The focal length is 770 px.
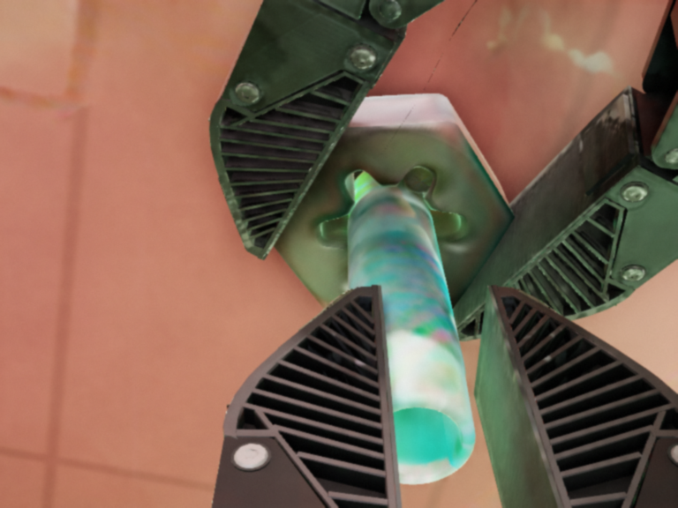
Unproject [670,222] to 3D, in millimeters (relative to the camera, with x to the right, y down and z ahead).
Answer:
(66, -6, 155)

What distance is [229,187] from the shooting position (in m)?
0.169

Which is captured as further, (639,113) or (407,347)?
(639,113)

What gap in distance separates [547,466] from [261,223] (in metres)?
0.092

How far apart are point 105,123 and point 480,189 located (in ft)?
0.315

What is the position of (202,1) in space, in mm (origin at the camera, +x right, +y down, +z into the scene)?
(-32, -60, 183)

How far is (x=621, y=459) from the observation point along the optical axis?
0.105 m

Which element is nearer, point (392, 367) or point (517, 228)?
point (392, 367)

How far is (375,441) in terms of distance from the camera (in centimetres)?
10.8

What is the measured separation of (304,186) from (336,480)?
75mm

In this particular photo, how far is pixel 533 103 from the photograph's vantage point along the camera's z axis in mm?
195

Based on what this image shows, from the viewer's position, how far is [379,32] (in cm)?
13.4

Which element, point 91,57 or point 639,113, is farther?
point 91,57

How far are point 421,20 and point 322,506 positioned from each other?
12.6 cm

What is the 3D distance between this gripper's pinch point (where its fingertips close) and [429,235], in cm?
3.1

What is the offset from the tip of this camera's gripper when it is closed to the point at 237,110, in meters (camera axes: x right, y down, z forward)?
(-0.032, -0.046, 0.000)

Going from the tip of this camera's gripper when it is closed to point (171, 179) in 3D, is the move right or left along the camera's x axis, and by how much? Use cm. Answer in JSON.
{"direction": "left", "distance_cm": 5.6}

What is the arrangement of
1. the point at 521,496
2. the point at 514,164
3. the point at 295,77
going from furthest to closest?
1. the point at 514,164
2. the point at 295,77
3. the point at 521,496

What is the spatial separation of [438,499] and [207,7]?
0.175 meters

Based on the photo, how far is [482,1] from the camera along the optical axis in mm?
183

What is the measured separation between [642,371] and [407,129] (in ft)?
0.255

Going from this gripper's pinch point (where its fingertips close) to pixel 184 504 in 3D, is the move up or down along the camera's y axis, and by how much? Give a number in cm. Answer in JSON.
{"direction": "down", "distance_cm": 6.8}

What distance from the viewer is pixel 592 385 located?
4.80 inches

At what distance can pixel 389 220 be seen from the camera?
0.172m

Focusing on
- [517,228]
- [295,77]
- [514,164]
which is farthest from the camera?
[514,164]

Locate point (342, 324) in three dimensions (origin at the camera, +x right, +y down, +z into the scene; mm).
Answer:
(1, 12, 133)

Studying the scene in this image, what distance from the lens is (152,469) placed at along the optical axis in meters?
0.257
